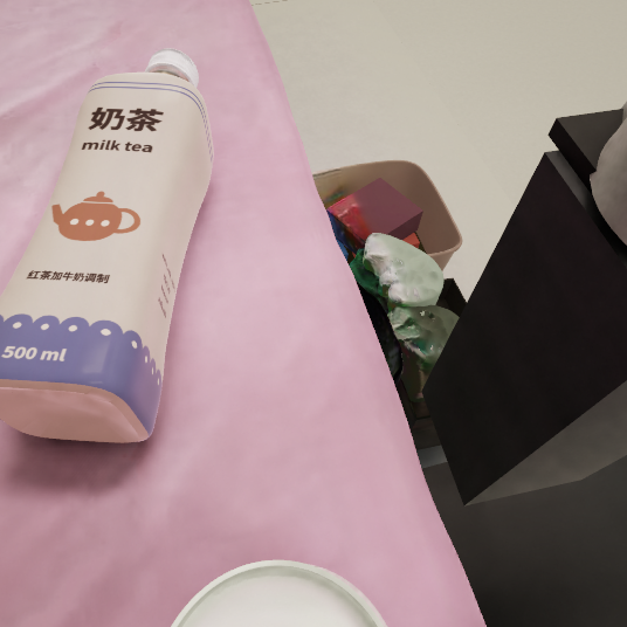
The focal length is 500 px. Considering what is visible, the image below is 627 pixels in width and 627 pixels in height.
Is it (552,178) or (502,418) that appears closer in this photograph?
(552,178)

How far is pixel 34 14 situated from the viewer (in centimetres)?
39.7

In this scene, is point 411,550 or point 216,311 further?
point 216,311

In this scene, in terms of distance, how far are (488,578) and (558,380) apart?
1.551ft

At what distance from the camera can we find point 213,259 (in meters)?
0.27

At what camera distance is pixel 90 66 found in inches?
14.19

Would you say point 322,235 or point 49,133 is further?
point 49,133

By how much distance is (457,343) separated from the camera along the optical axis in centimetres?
49.7

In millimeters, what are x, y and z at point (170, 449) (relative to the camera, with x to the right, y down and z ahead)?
(-61, 58, 209)

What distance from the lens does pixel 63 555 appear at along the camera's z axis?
18.5 cm

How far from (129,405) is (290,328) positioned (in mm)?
92

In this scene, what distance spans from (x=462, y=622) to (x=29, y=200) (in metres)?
0.30

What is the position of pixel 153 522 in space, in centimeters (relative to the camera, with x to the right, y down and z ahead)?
(-6.3, 8.2, 19.3)

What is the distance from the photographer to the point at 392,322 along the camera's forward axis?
75.7 centimetres

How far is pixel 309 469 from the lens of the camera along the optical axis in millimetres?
207

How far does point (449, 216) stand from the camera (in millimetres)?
923

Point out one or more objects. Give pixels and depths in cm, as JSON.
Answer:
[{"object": "milk tea bottle", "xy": [122, 219], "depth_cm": 20.3}]

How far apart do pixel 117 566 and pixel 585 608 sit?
2.367 feet
